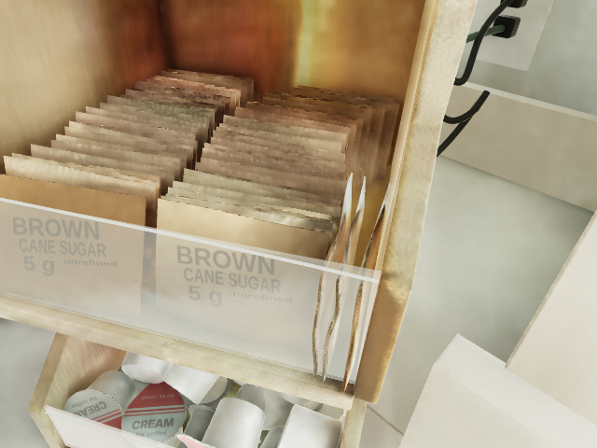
In this image, is the spot at pixel (x=31, y=77) over 300 millimeters away from the camera?
[1] No [2] Yes
1
Tell me how far into the scene the spot at pixel (x=501, y=208) sits, measured from the camera.
[1] 254 millimeters [2] 493 millimeters [3] 131 millimeters [4] 957 millimeters
2
I'm wondering how far the spot at pixel (x=31, y=77) is from the spot at pixel (x=76, y=131).
[1] 26 millimeters [2] 51 millimeters [3] 194 millimeters [4] 99 millimeters
1
Tell me the distance from the viewpoint to the spot at pixel (x=447, y=195).
[1] 1032 millimeters [2] 510 millimeters
2
